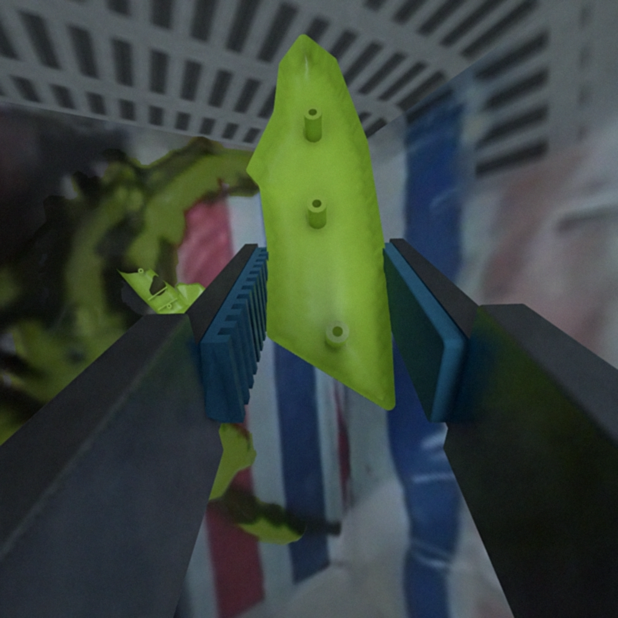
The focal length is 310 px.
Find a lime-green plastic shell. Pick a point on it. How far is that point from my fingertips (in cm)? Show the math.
Where the fingertips would meet: at (323, 270), depth ~ 8.8 cm
Lime-green plastic shell: at (324, 317), depth ~ 8.3 cm
Forward = object depth - fingertip depth = 8.3 - 8.8 = -0.5 cm
Right of the fingertips ~ 0.0 cm
Down from the fingertips ~ 1.3 cm
Distance = sqrt(forward**2 + right**2 + down**2) = sqrt((-0.5)**2 + 0.0**2 + 1.3**2) = 1.4 cm
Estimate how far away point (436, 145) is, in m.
0.337
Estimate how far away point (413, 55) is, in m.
0.282
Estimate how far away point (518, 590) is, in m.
0.031
